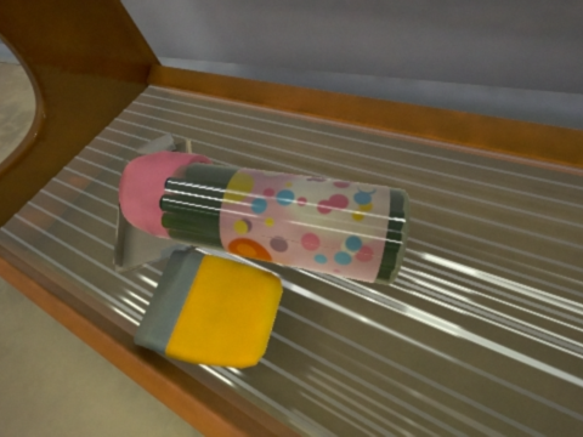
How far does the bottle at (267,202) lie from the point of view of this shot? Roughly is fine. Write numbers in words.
nine centimetres
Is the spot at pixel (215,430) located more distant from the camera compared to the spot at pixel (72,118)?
no
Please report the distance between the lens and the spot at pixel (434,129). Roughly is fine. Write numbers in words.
fourteen centimetres
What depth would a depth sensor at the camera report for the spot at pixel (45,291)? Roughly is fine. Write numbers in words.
thirteen centimetres
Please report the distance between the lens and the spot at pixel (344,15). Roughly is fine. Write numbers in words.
eighteen centimetres
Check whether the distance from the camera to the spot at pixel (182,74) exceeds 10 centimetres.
yes
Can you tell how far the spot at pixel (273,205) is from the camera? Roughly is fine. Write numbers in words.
nine centimetres
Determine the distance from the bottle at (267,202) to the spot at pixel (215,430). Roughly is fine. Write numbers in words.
eight centimetres
